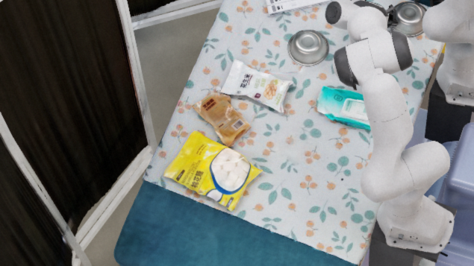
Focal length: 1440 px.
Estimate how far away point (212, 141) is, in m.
4.351
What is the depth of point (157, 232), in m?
4.248
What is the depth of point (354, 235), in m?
4.216
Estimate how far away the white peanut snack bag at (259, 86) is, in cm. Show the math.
Real size ≈ 19.0 cm
Opposite edges: (228, 75), (284, 95)
Size in the image = sqrt((284 - 228)^2 + (95 - 75)^2) = 59 px
Depth = focal length * real size / size in the image = 1440 * 19.0 / 59 = 463.7 cm
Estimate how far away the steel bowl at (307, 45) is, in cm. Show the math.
Real size ≈ 13.0 cm
Opposite edges: (287, 48), (329, 48)
Size in the image = 329 - 287 = 42 px
Depth = focal length * real size / size in the image = 1440 * 13.0 / 42 = 445.7 cm
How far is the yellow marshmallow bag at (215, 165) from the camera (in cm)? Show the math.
Real size ≈ 16.4 cm
Opposite edges: (201, 194), (226, 146)
Size in the image = sqrt((226 - 201)^2 + (194 - 146)^2) = 54 px
Depth = focal length * real size / size in the image = 1440 * 16.4 / 54 = 437.3 cm
